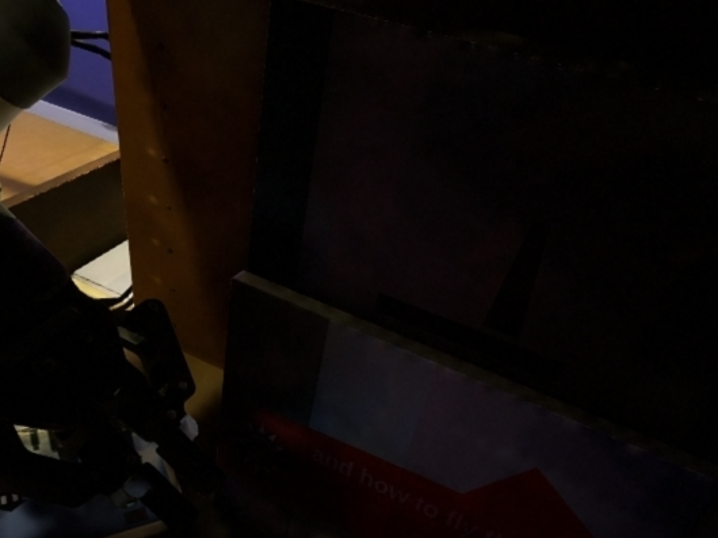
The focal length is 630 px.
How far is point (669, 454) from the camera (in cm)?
23.6
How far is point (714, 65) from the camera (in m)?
0.237
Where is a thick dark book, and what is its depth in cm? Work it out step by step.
Location: (499, 144)
Opposite edges: (502, 376), (580, 51)
Size in the image = sqrt((580 - 502)^2 + (376 - 51)^2) = 334 px
Actual size: about 11.9 cm
Depth = focal length * actual size / size in the image = 630 * 11.9 / 334 = 22.4 cm
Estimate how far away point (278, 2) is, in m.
0.228
